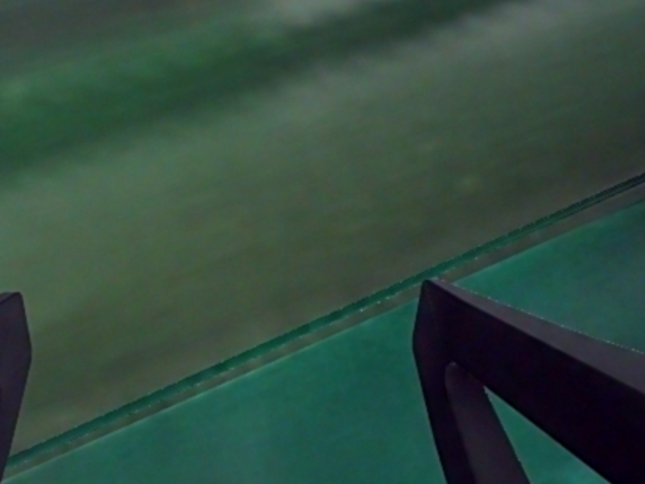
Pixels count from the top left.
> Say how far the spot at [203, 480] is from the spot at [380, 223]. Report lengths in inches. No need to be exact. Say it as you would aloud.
Four inches.
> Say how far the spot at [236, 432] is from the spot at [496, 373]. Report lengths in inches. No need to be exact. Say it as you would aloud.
Five inches.
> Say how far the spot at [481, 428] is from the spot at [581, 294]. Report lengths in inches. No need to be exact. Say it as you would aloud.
Six inches.
